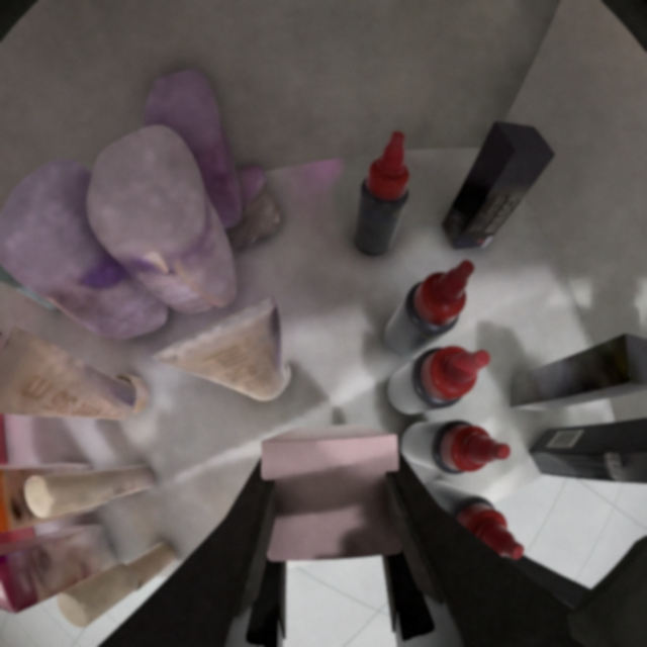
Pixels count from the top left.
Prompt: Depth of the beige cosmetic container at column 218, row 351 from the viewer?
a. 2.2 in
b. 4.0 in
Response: b. 4.0 in

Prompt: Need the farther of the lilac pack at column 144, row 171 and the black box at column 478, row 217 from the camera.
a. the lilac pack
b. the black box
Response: b. the black box

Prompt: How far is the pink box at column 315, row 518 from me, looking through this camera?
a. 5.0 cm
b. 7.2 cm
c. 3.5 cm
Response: b. 7.2 cm

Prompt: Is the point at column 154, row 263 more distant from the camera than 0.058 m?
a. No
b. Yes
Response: b. Yes

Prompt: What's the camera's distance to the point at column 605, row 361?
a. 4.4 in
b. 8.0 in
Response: a. 4.4 in

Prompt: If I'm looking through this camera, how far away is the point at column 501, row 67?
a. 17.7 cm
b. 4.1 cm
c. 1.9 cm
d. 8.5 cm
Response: a. 17.7 cm

